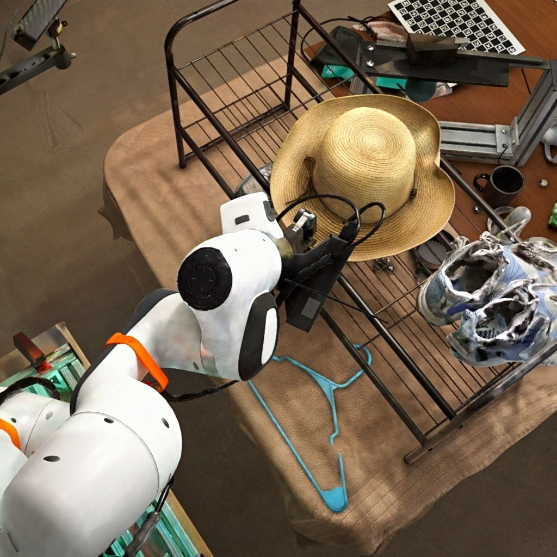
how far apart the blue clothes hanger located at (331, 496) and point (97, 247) About 133 cm.
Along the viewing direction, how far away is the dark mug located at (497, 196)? It's about 146 cm away.
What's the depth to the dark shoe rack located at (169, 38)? I'd estimate 119 cm.
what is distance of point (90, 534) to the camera About 55 cm from the camera.
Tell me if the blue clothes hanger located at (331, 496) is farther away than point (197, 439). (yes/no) No
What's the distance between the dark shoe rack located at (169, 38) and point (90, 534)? Just about 89 cm.
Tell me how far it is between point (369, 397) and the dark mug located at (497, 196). It's about 51 cm.
